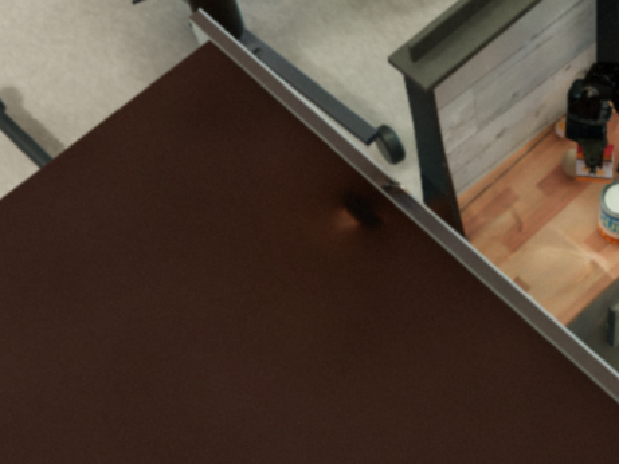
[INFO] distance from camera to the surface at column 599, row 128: 1.52m
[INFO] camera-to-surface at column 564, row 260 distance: 1.72m
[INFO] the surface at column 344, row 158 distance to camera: 1.69m
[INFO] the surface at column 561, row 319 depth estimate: 1.67m
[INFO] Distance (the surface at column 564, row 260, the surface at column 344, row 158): 0.35m
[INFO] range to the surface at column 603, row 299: 1.76m
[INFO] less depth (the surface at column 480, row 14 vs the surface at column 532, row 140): the surface at column 480, row 14
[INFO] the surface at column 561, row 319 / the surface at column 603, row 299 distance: 0.12m
